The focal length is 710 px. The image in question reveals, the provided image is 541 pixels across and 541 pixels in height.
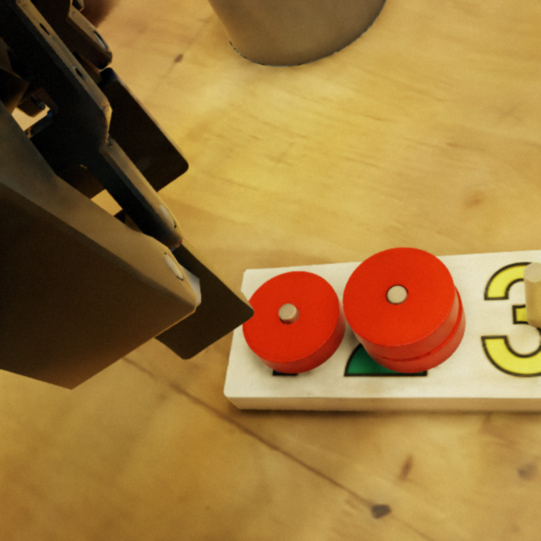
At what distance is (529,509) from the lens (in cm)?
21.3

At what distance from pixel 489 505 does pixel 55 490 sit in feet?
0.528

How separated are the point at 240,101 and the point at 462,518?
0.723 feet

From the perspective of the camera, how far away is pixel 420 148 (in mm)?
296

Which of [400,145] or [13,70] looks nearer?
[13,70]

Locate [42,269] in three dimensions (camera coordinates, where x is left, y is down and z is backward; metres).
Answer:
(0.029, 0.000, -0.089)

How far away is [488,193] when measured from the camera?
0.274 meters

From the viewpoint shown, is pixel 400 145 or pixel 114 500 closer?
pixel 114 500

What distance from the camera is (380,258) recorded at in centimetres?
23.6

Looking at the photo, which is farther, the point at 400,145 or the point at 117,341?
the point at 400,145

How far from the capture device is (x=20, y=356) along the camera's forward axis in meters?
0.103

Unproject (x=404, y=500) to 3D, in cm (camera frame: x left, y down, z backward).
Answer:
(-4.3, 7.4, -22.7)

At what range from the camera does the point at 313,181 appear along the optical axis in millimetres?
307

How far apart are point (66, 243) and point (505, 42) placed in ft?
0.900

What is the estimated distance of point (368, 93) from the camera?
0.323 meters

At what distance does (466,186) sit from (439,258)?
0.142ft

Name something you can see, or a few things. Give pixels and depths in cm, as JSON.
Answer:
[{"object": "red ring", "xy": [428, 361], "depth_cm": 22.7}]

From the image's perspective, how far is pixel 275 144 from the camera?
326 mm
